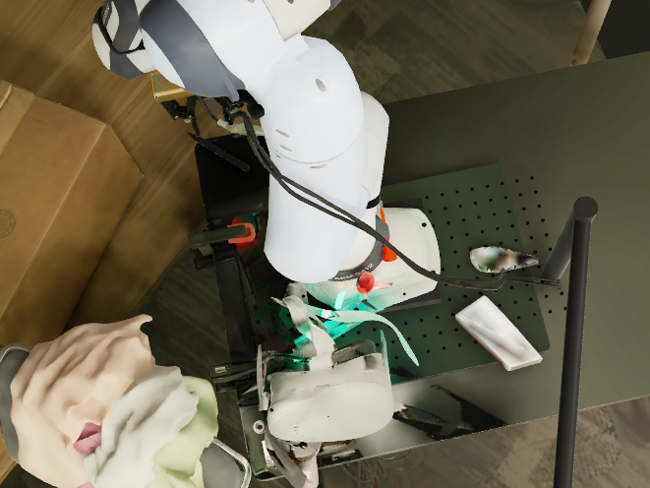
### Give the 3D distance separating the spot at pixel column 223, row 282 and the spot at pixel column 543, row 380. Answer in meters.
0.53

### Estimate how far from the lens the spot at pixel column 9, row 282 is. Answer in meters.
1.65

### Range to the green towel near column 176, row 471, in meters?
1.46

### Camera distance of the spot at pixel column 86, row 28, in meters?
2.08

